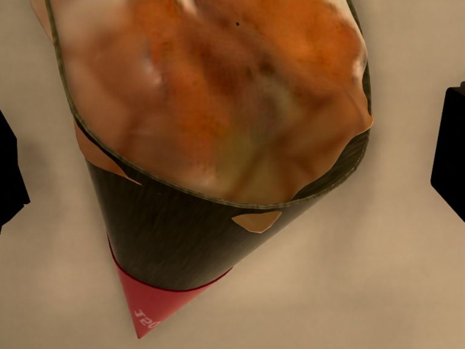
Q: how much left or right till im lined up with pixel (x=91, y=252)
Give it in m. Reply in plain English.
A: About 0.039 metres to the left.
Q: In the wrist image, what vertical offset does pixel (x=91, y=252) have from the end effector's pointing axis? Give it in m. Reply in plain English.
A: That's 0.046 metres down, gripper frame.
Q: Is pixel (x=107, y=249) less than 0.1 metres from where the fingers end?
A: Yes.
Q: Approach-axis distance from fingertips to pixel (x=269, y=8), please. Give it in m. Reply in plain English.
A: About 0.008 metres along the axis.
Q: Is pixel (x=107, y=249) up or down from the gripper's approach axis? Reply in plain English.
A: In the end effector's frame, pointing straight at pixel (x=107, y=249) requires the gripper to move down.
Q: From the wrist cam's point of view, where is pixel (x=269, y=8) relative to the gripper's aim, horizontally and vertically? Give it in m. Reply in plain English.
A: Move the gripper 0.008 metres to the right and 0.023 metres up.
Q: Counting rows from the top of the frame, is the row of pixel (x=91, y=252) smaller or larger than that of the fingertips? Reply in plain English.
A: The row number is larger for pixel (x=91, y=252).
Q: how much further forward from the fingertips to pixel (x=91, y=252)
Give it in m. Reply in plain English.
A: Around 0.032 metres forward.
